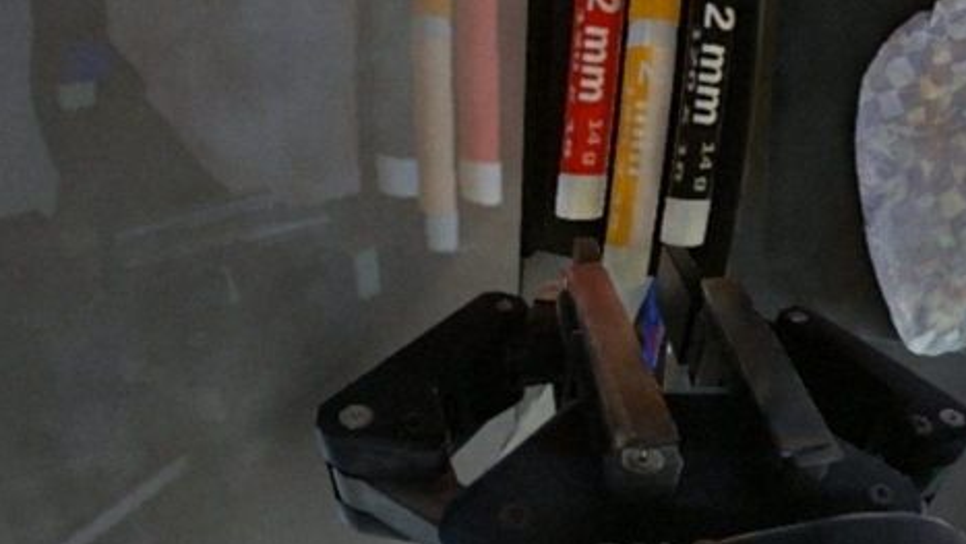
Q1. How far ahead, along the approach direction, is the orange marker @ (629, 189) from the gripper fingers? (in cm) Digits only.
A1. 1.4

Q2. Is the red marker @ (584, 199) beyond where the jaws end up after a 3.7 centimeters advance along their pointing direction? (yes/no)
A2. no

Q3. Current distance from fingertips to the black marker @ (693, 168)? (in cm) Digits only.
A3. 3.9

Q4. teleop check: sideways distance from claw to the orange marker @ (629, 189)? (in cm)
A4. 0.1 to the right

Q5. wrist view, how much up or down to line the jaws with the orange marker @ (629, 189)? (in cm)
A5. 2.3 up

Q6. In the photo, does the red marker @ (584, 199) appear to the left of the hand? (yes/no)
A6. yes

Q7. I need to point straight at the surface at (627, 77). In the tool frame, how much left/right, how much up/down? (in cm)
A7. 0.1 to the left, then 6.0 up

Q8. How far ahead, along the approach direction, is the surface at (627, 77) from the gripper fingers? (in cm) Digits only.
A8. 1.8

